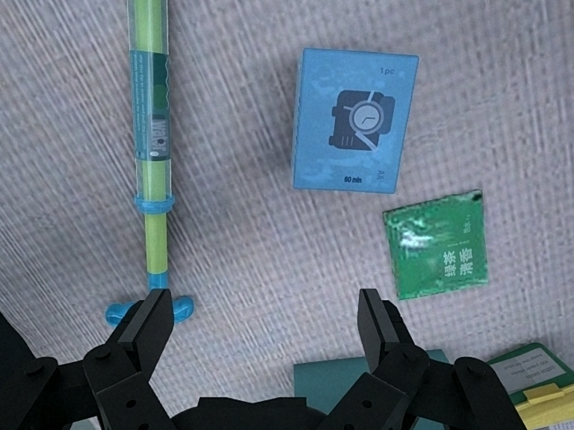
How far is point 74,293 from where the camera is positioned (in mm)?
350

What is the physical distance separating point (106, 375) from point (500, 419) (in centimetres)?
11.3

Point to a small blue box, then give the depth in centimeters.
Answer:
[356, 142], 22.2 centimeters

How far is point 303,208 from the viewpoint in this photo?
0.32 meters

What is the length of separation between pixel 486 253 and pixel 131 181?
1.111ft

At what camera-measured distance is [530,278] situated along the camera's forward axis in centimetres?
34.8

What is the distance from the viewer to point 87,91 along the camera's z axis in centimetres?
28.5

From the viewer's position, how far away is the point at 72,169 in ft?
1.01

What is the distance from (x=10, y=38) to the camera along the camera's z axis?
271 mm

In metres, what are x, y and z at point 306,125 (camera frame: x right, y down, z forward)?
(0.012, -0.056, 0.218)

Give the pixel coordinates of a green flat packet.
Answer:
[424, 265]

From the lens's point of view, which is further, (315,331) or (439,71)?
(315,331)

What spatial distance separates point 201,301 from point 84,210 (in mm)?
139

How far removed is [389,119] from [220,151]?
148 mm

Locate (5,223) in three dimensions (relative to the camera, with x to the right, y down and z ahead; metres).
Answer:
(-0.261, 0.008, 0.324)

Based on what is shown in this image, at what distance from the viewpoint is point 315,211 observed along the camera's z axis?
0.32 meters

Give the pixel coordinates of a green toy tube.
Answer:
[156,101]

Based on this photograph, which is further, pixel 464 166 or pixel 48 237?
pixel 48 237

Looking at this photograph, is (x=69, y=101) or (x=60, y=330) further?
(x=60, y=330)

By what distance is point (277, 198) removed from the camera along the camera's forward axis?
317mm
